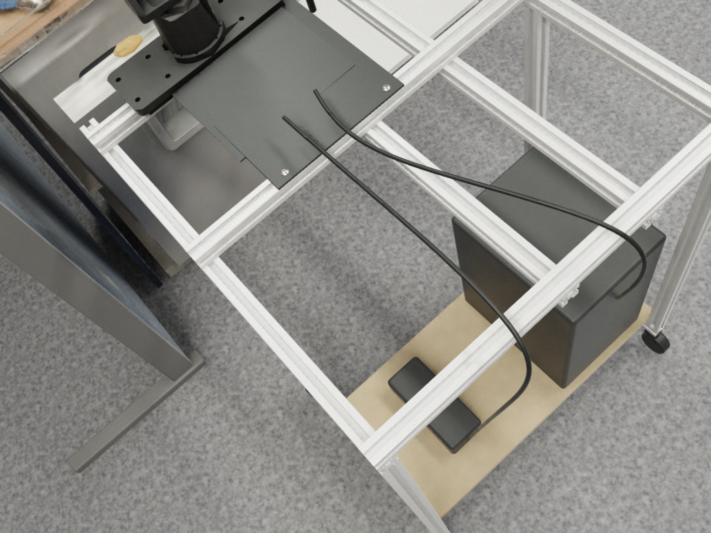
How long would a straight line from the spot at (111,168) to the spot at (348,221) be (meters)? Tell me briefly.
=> I get 0.445 meters.
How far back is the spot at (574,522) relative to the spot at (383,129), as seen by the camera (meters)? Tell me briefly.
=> Around 0.348 meters deeper.
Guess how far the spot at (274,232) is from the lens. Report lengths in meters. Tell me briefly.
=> It's roughly 1.416 meters from the lens.
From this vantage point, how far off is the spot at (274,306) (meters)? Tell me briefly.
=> It's roughly 1.348 meters from the lens.
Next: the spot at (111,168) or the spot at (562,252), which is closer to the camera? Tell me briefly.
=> The spot at (562,252) is in front.
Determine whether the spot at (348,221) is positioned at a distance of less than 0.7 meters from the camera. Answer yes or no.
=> no
